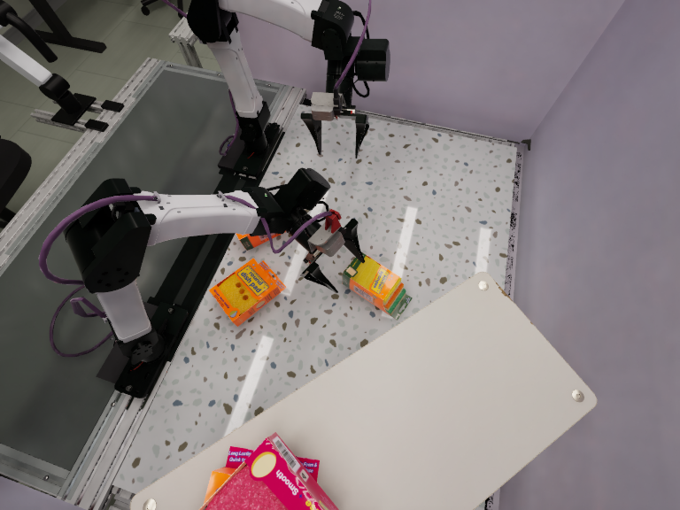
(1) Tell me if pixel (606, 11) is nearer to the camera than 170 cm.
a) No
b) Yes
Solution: b)
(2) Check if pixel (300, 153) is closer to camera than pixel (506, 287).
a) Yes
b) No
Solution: b)
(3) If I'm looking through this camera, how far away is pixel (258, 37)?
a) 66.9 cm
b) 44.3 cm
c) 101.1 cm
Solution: c)
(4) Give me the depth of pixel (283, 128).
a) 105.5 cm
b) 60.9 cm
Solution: a)
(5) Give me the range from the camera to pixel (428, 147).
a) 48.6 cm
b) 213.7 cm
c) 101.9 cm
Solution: c)
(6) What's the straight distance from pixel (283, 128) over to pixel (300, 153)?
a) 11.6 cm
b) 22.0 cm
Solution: a)
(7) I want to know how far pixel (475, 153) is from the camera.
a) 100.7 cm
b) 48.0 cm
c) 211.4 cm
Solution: a)
